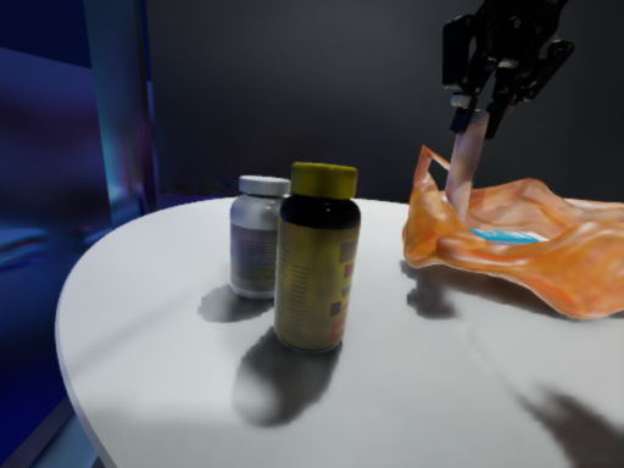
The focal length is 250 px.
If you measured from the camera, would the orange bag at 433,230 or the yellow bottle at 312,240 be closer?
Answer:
the yellow bottle
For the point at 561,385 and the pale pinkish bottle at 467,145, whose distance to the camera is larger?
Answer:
the pale pinkish bottle at 467,145
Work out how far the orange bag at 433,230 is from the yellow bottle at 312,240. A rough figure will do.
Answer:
8 inches
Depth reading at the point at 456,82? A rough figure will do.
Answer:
10 inches
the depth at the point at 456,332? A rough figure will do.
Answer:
8 inches
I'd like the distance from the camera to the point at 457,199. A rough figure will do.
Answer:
12 inches
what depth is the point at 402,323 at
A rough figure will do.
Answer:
8 inches
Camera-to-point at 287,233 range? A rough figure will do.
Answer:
6 inches
